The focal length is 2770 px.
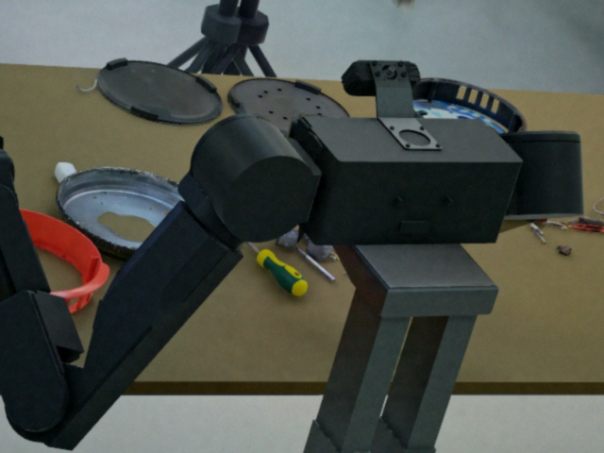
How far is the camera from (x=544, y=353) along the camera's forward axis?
13.009ft

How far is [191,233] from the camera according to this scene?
326.5 cm

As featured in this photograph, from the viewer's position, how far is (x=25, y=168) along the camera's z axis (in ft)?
13.303

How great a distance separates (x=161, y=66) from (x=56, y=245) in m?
0.681

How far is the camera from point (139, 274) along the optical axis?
3285mm

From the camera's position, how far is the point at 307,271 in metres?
3.999

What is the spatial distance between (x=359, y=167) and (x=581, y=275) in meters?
1.016

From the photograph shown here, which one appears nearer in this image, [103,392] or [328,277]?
[103,392]

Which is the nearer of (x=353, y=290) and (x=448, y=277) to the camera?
(x=448, y=277)

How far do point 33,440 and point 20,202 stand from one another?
71.9 centimetres

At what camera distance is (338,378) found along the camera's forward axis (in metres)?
3.385

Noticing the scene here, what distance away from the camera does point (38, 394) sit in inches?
129.58

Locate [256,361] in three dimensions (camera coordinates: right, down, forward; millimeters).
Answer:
(-62, 183, 3741)

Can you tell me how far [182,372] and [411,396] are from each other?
389 millimetres

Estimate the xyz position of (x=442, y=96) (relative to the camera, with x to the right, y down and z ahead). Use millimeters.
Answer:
(230, -213, 4551)

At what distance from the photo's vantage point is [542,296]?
4115 millimetres

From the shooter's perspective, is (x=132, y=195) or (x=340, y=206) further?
(x=132, y=195)
